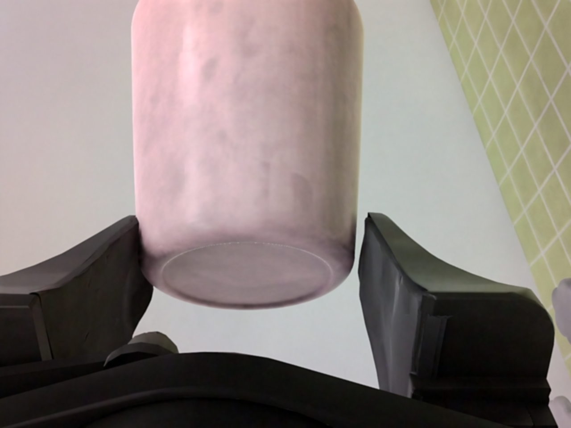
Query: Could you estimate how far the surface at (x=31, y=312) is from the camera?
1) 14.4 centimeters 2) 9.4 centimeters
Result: 2) 9.4 centimeters
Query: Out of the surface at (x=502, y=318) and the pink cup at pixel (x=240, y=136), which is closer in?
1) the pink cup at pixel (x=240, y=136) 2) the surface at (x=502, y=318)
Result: 2) the surface at (x=502, y=318)
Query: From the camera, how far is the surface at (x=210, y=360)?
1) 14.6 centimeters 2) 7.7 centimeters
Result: 2) 7.7 centimeters
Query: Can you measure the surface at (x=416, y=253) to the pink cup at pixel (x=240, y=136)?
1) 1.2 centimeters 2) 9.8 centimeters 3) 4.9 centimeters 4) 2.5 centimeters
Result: 3) 4.9 centimeters
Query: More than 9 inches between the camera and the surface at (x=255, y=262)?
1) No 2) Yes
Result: 1) No
